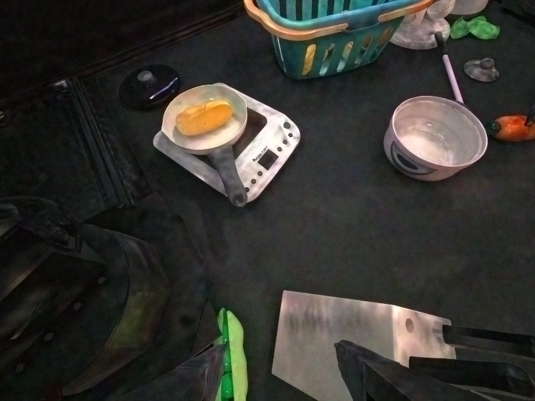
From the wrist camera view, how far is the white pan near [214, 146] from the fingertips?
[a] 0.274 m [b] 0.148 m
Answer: [a]
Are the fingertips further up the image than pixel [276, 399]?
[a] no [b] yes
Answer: [b]
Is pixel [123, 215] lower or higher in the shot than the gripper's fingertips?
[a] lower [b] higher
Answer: [b]
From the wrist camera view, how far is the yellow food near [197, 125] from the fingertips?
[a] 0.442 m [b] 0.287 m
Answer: [b]
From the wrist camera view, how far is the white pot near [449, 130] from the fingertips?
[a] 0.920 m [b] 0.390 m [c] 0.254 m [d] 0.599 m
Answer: [b]
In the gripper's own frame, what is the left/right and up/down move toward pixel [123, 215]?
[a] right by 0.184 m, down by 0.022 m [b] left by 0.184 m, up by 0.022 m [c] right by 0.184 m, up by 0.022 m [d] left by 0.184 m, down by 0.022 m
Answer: [b]
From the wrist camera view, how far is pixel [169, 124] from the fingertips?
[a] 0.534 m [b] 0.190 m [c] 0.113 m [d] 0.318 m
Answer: [d]
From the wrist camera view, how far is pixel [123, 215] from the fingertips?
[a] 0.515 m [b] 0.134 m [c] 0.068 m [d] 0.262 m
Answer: [d]
